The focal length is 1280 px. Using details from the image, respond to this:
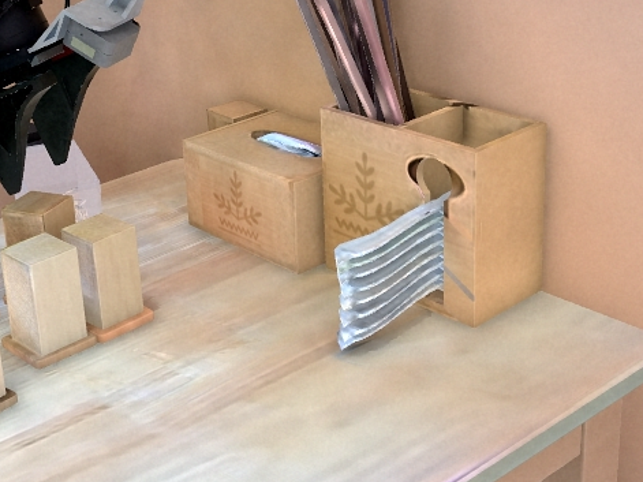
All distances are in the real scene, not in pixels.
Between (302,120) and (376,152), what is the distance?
7.93 inches

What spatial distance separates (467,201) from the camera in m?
0.970

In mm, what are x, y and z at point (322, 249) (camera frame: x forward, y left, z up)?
(1116, -1, -7)

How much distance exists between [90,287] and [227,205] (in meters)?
0.191

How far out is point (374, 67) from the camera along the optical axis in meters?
0.982

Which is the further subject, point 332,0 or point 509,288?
point 509,288

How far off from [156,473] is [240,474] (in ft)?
0.184

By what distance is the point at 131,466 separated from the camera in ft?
2.799

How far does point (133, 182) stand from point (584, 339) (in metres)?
0.530

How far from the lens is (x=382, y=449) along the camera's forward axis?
2.827ft

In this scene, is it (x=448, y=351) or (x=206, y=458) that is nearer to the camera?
(x=206, y=458)

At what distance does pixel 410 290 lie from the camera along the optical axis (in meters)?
1.008

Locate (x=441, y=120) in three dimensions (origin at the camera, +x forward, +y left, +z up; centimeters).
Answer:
(103.6, -9.7, 9.7)

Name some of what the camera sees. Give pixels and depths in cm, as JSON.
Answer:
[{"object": "wooden tissue box", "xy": [239, 189], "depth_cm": 113.0}, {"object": "wooden chopstick holder", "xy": [511, 182], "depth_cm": 99.0}]

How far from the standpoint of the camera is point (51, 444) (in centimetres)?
88.0

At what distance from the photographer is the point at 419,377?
94.5 centimetres

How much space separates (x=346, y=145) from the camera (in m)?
1.048

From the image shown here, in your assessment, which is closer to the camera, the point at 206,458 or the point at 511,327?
the point at 206,458
